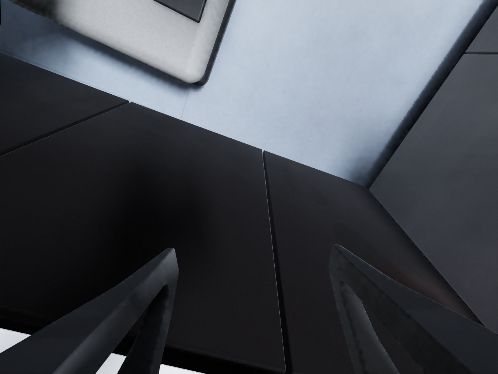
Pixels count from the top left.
- How much do the fingers need to go left or right to get in line with the surface at <193, 352>? Report lengths in cm. Write numbers in words.
- Five centimetres to the left.
- distance camera the surface at <13, 191>
Report lengths in cm. Write numbers in words.
- Thirty-two centimetres.
- Which way is the surface at <160, 193> from the fingertips, left or right, and how far? Report lengths in cm. Write numbers in words.
- Fifteen centimetres to the left.
- Identify whether the surface at <13, 191> is left or right of the gripper in the image.
- Left.
- From the tips of the fingers, how far forward along the approach axis is the surface at <160, 193>? Report lengths in cm. Write numbers in words.
- Twenty-nine centimetres.
- How far is the surface at <193, 352> displaced vertically from the end effector's aim, in the end effector frame? Report lengths in cm. Write numbers in words.
- Seventeen centimetres down.
- how far in front of the tool tip is the surface at <193, 352>, along the approach
Report lengths in cm. Write numbers in words.
- Six centimetres.
